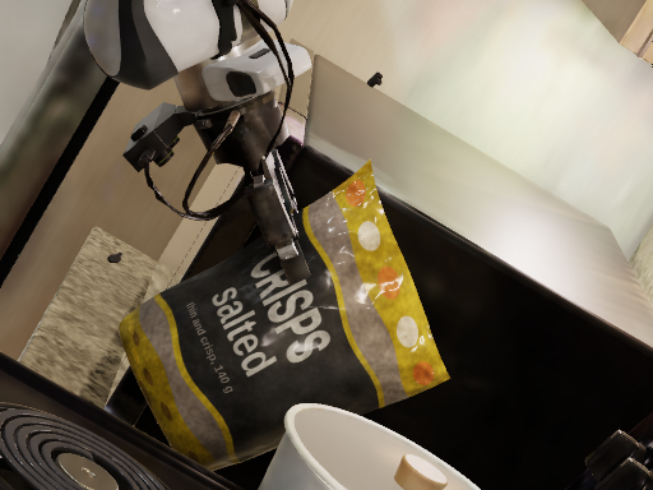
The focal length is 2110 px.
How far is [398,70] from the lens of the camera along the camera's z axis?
265.8 centimetres

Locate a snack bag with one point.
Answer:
(244, 369)

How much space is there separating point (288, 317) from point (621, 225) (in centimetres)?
89.3

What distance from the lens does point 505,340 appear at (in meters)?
2.043

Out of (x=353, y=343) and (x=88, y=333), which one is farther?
(x=88, y=333)

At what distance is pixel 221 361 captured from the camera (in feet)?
6.277

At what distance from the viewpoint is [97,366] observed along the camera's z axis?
222.4cm

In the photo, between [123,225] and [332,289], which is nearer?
[332,289]

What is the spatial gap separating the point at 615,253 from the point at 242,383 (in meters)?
0.698

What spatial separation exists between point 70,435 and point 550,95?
1.064 m

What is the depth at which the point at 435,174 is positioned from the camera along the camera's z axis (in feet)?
7.424

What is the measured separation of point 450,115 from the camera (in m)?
2.670

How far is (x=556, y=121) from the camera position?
2669 mm

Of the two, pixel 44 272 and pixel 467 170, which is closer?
pixel 467 170

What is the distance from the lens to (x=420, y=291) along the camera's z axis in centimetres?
203.2

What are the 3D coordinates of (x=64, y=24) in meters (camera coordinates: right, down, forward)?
(-0.422, -0.354, 3.401)

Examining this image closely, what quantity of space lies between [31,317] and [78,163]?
0.699 ft

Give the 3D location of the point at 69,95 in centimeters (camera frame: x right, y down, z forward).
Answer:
(-33.0, -19.3, 271.4)
